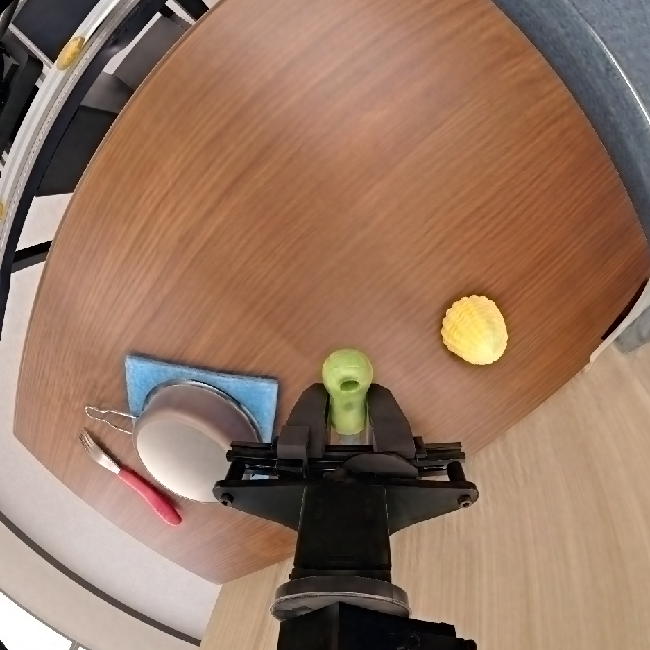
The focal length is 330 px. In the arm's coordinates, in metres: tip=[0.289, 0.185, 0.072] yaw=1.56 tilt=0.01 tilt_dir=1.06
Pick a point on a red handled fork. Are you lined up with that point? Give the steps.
Red handled fork: at (100, 456)
Going straight down, the gripper lands at: (349, 371)
Offset right in the image: about -0.231 m
Offset up in the image: about -0.091 m
Image right, in the arm's axes = (cos(yaw), sin(yaw)) = (cos(1.56), sin(1.56)) = (0.011, 1.000)
Image up, in the arm's axes = (-sin(yaw), cos(yaw)) = (-1.000, 0.011)
Move = offset right * image right + offset up * image up = -0.231 * (0.011, 1.000) + (-0.091) * (-1.000, 0.011) = (0.088, -0.232) m
Target = tip + move = (0.289, 0.185) + (0.088, -0.232) = (0.377, -0.047) m
Length of the move = sqrt(0.088^2 + (-0.232)^2) = 0.248 m
Lined up (within 0.02 m)? 0.248 >= 0.02, so no
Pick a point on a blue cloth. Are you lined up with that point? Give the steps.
Blue cloth: at (139, 383)
Going straight down, the gripper lands at: (349, 371)
Offset right in the image: about -0.148 m
Offset up in the image: about -0.009 m
Image right, in the arm's axes = (cos(yaw), sin(yaw)) = (cos(1.56), sin(1.56)) = (0.011, 1.000)
Image up, in the arm's axes = (-sin(yaw), cos(yaw)) = (-1.000, 0.011)
Move = offset right * image right + offset up * image up = -0.148 * (0.011, 1.000) + (-0.009) * (-1.000, 0.011) = (0.007, -0.148) m
Target = tip + move = (0.289, 0.185) + (0.007, -0.148) = (0.296, 0.037) m
Length of the move = sqrt(0.007^2 + (-0.148)^2) = 0.148 m
Lined up (within 0.02 m)? 0.148 >= 0.02, so no
